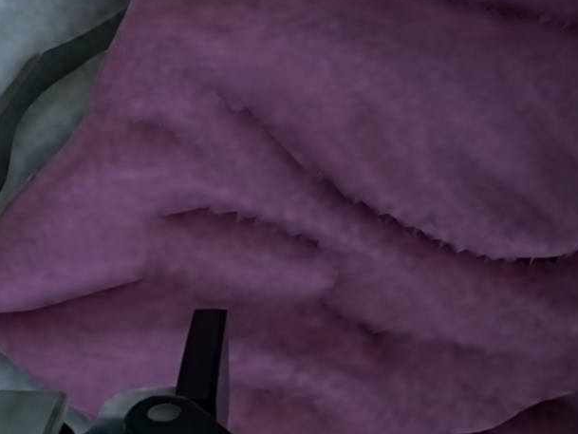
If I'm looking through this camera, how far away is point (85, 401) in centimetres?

20.7 cm

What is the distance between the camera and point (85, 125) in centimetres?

19.1 cm

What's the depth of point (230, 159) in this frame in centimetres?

18.8 cm

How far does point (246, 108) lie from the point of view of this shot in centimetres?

18.9 cm

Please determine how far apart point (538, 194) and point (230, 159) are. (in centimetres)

7.2 cm

